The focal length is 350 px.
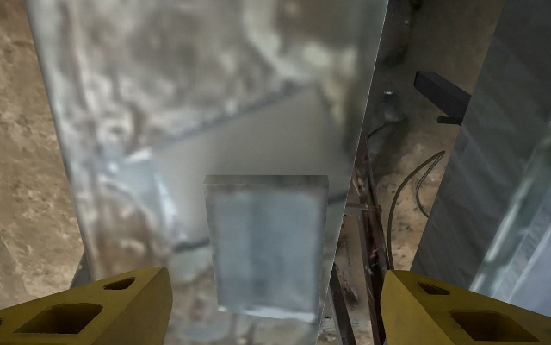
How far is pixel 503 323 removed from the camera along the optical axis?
0.068 m

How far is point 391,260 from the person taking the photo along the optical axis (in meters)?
0.715

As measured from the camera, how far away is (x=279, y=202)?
8.9 cm

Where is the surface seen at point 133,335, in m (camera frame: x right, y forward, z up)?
(-0.029, 0.073, -0.034)

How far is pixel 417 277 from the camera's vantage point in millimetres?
84

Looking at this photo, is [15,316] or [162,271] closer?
[15,316]

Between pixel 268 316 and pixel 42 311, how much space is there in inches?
2.48

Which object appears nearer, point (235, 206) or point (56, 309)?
point (56, 309)

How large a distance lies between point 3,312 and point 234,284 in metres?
0.054

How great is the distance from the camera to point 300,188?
0.287 ft

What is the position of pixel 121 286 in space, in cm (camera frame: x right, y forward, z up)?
(-3.5, 8.1, -2.6)

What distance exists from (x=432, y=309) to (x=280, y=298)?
4.9cm

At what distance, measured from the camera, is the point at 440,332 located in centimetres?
6.3

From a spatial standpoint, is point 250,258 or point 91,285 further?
point 250,258

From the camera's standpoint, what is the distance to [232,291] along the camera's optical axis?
0.345 feet

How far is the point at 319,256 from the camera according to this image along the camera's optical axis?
0.098 meters

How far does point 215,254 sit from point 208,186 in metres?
0.022
